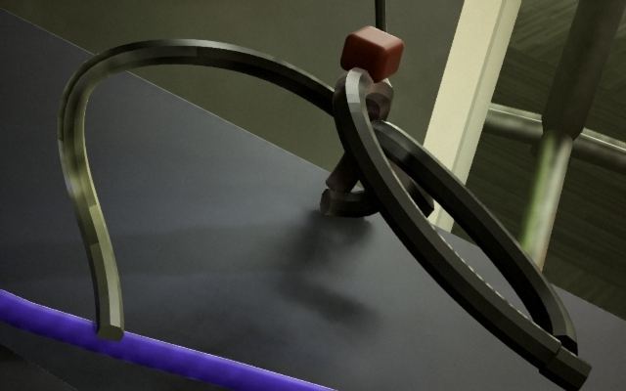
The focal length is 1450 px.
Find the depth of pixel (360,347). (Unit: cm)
33.7 cm

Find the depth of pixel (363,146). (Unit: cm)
29.6 cm

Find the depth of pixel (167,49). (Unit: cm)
29.9 cm

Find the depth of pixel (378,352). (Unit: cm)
33.7 cm

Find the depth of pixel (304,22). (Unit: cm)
122.7 cm

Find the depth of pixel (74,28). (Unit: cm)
137.5 cm

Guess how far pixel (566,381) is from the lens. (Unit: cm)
28.2 cm

